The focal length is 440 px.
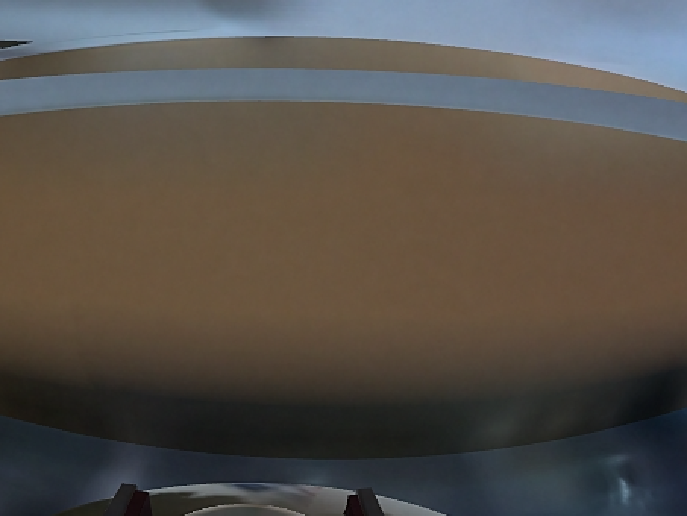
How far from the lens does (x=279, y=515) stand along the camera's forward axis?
0.088m

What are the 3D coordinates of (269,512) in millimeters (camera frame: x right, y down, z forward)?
(-15, 59, 89)

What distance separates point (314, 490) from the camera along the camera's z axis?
154 millimetres

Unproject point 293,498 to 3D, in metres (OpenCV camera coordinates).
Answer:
(-0.015, 0.088, 0.143)

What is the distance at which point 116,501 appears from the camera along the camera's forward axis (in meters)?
0.073

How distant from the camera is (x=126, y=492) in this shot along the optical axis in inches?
3.05

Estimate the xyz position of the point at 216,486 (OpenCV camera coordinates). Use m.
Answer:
(-0.046, 0.091, 0.152)

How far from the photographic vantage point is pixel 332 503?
0.464ft

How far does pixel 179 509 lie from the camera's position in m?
0.125

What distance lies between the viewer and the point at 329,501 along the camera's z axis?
0.143 metres

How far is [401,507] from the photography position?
0.143 m

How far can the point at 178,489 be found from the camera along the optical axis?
145 millimetres
